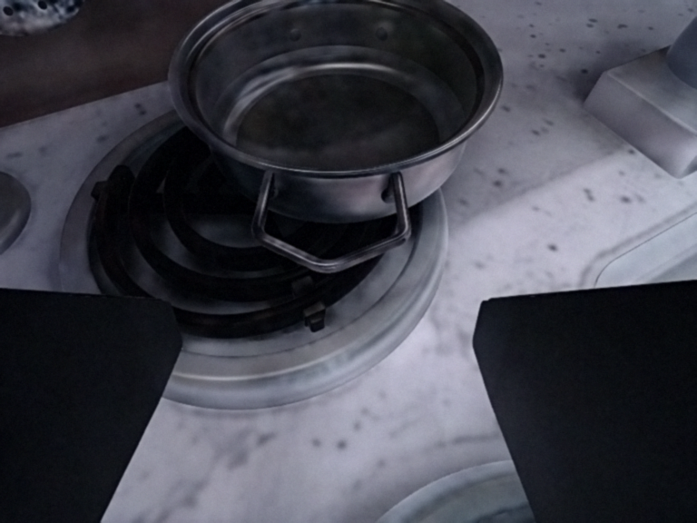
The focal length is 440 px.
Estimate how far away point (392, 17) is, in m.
0.161
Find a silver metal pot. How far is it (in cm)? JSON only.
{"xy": [334, 117], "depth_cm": 16.2}
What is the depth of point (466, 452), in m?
0.117
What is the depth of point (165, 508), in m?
0.110
